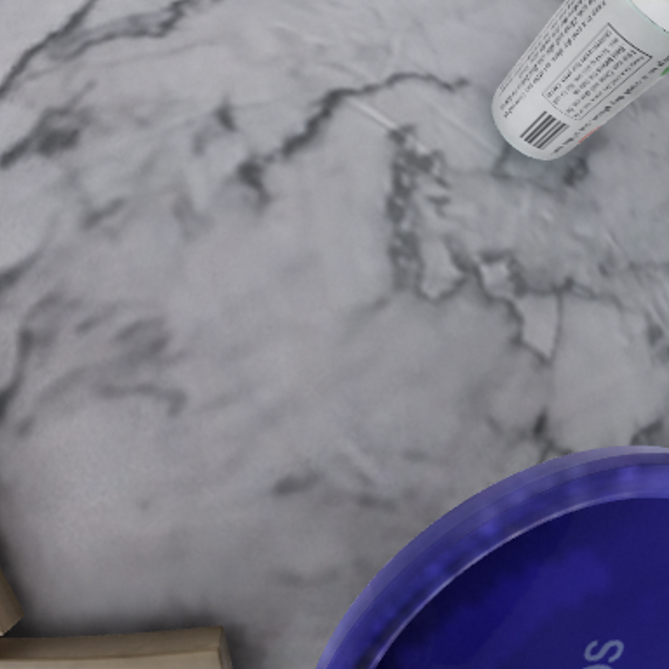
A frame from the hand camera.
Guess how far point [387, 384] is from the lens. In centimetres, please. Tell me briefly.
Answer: In this image, the depth of point [387, 384] is roughly 14.5 cm.
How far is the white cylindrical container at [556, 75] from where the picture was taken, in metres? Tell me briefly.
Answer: Looking through the camera, the white cylindrical container at [556, 75] is about 0.120 m away.
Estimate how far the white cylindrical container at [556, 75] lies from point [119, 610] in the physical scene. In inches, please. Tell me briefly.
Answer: A string stretched from point [119, 610] to the white cylindrical container at [556, 75] would measure 7.2 in.
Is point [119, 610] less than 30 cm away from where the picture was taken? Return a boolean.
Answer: true
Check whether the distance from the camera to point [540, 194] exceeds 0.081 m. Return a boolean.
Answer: true
